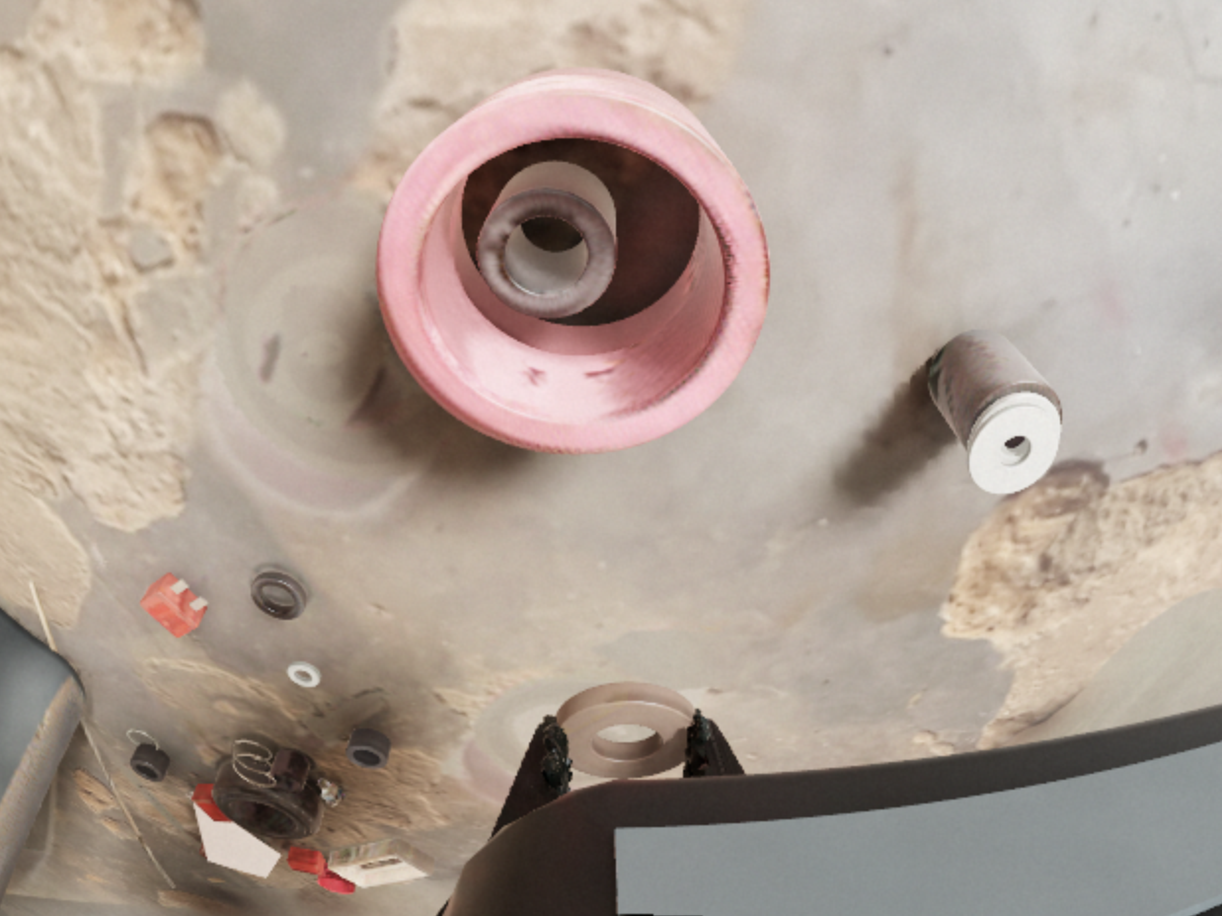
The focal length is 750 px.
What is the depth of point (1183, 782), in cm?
1.7
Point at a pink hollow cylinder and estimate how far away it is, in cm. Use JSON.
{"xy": [437, 310], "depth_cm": 13.7}
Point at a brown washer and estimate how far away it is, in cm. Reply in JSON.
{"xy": [581, 719], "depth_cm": 11.4}
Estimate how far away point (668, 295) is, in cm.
17.5
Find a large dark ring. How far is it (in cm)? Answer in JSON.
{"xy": [267, 818], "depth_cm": 33.5}
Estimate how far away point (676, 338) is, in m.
0.150
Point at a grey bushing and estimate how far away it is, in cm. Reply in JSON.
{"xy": [514, 283], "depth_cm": 14.8}
